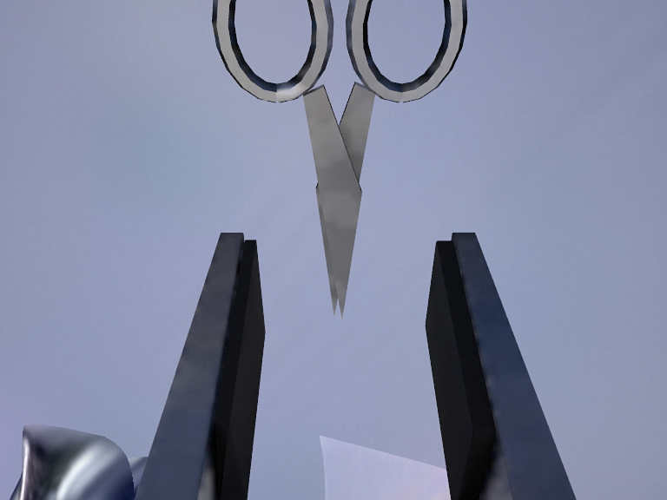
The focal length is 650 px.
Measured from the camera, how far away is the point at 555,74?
0.409ft

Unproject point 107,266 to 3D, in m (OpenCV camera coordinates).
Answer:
(-0.055, 0.004, 0.157)

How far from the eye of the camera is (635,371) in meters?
0.184

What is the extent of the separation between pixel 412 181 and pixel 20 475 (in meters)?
0.173

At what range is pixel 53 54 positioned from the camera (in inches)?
4.81

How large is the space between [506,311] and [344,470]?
7.4cm

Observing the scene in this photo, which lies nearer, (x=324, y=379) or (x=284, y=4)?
(x=284, y=4)

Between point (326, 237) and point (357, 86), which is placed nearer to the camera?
point (357, 86)

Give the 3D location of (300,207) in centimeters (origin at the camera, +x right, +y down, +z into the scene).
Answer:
(-0.7, -1.0, 14.6)

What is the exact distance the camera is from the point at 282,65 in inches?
4.87

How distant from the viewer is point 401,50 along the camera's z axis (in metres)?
0.122

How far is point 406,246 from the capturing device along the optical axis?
0.502ft

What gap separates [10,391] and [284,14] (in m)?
0.140

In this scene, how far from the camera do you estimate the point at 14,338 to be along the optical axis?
17.5 centimetres

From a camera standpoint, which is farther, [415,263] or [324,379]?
[324,379]

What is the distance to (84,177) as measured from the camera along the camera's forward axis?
0.461 feet

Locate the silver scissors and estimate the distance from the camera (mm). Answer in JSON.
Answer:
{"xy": [346, 148], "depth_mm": 133}

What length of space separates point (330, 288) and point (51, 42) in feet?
0.265
